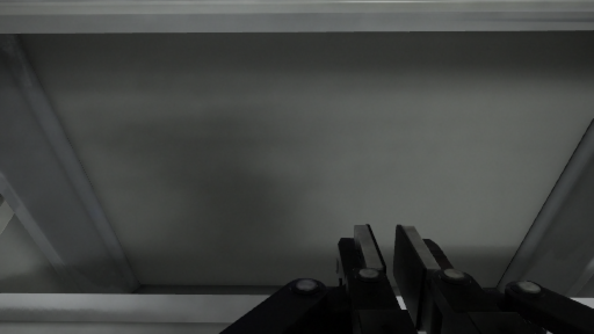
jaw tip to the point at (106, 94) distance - 298 mm
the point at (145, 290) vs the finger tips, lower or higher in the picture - Lower
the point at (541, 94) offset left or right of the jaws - 169 mm right
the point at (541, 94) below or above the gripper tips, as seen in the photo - Above
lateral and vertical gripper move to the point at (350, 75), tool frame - 7 mm right / 57 mm up
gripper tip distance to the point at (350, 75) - 214 mm
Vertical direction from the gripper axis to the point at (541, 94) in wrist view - Up
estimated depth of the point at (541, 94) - 361 mm
